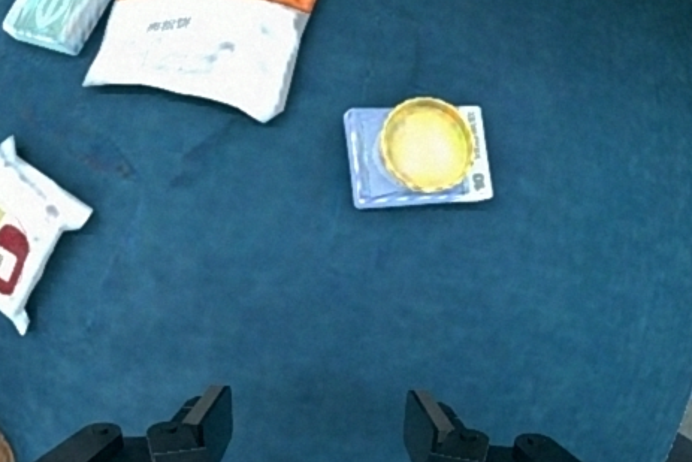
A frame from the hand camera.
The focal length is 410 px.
For the arm to point straight at the white snack packet located at (3,217), its up/down shift in the gripper's own frame is 8.2 cm up.
Measured at the fingertips, my distance to the yellow lid located at (443,148) is 14.1 cm.
You point straight at the surface at (241,184) after moving 4.5 cm to the left and 9.5 cm up.
The lateral shift required before the jaws line up with the surface at (263,295) is 3.2 cm to the left.
The off-center distance of the white snack packet located at (3,217) from the gripper centerline is 19.5 cm to the left.
Aligning the TCP with the surface at (133,259) requires a shift to the left.
